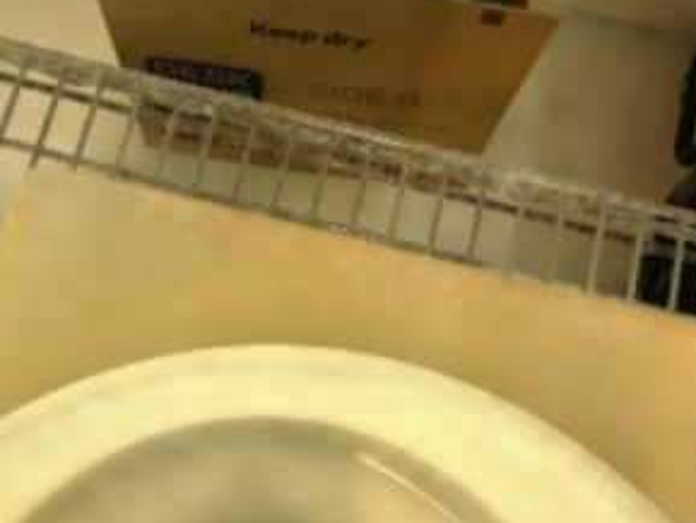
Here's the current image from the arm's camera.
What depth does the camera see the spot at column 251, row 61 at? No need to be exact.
91 centimetres
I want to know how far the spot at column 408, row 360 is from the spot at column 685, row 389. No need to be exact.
6 centimetres
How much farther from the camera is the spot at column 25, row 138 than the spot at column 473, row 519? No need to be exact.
99 centimetres
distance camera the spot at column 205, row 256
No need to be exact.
16 centimetres
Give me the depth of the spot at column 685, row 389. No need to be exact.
17 centimetres
